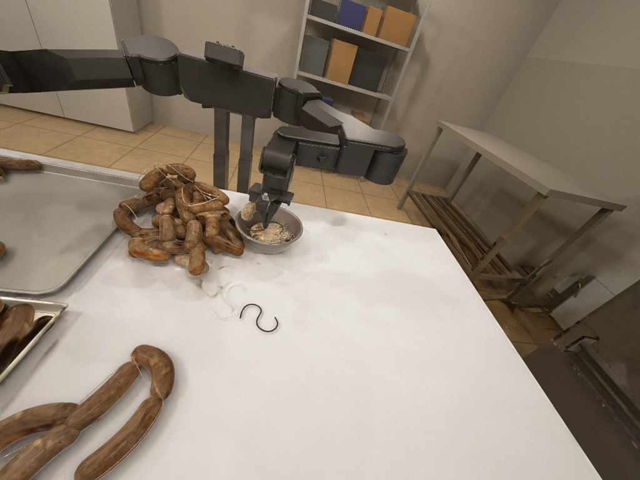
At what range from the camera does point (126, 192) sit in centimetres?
79.7

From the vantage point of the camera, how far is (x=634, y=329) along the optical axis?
3.299 ft

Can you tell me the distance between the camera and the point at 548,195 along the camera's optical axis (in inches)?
55.01

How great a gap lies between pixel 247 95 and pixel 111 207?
504 millimetres

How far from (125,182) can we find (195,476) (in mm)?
815

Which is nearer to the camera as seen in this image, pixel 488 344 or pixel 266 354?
pixel 266 354

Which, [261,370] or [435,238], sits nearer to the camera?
[261,370]

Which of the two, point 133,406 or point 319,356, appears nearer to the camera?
point 133,406

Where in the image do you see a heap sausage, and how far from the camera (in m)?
(181, 169), 0.731 m

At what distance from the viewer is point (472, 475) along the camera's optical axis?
1.474 feet

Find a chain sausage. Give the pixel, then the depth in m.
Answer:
(30, 419), 0.343 m

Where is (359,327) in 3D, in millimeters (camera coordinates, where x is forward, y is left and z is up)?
(630, -97, -213)

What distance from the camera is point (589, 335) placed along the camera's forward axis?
1.141 metres

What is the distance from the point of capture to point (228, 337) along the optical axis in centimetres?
52.9

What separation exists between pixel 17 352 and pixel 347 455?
551 mm

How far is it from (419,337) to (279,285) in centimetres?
38.0

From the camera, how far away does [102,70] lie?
0.657 meters

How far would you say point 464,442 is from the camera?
1.601ft

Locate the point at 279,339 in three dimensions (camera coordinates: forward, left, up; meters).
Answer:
(0.555, 0.087, -0.213)
